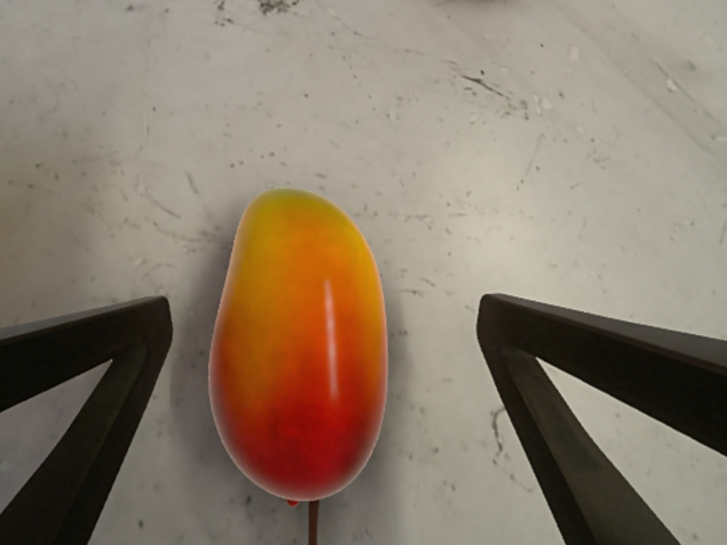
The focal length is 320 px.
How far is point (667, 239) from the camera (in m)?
0.130
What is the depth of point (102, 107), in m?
0.141
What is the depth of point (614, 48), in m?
0.160
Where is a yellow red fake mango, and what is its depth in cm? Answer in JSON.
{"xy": [302, 346], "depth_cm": 6.7}
